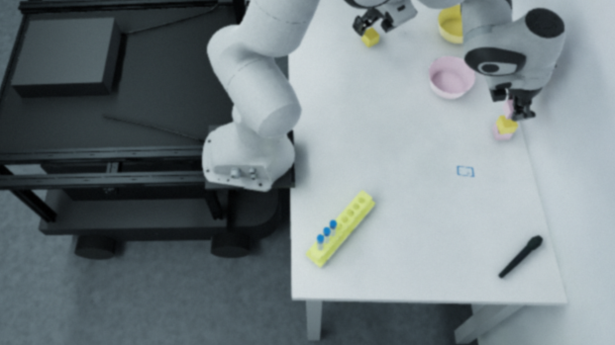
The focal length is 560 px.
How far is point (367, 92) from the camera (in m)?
1.51
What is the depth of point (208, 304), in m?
1.97
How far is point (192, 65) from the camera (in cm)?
162.3
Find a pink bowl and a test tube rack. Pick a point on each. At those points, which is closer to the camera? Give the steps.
Pink bowl: pixel (450, 83), depth ≈ 150.2 cm
Test tube rack: pixel (352, 213), depth ≈ 131.7 cm
Comparison: 131.7 < 150.2
Closer: test tube rack
